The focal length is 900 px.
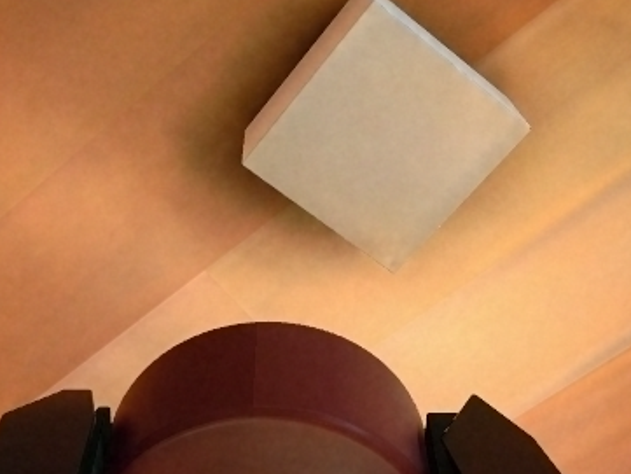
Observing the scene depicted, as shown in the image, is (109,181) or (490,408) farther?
(109,181)

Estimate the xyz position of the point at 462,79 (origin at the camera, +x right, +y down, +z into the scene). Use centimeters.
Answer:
(2.0, -2.2, 12.4)

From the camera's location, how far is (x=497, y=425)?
104 millimetres

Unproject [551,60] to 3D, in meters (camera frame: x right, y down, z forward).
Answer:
(0.036, -0.027, 0.140)

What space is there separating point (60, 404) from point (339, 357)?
0.033m

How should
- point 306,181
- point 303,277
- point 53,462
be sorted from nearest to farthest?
point 53,462 < point 306,181 < point 303,277

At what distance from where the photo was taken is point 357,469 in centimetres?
9.6

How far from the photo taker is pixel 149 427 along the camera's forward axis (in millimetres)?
95

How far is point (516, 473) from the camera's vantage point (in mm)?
96

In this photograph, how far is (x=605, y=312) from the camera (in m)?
0.159

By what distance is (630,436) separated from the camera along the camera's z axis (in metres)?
0.171

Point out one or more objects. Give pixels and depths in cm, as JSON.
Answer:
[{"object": "small light wooden block", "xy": [374, 149], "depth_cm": 12.8}]

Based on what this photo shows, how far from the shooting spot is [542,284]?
156 millimetres

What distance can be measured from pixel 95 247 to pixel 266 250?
0.095 ft

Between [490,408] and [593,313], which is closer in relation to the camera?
[490,408]

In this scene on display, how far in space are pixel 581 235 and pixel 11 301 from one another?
0.098 metres

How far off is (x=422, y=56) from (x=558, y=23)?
0.027 meters

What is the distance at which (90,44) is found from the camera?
0.446 ft
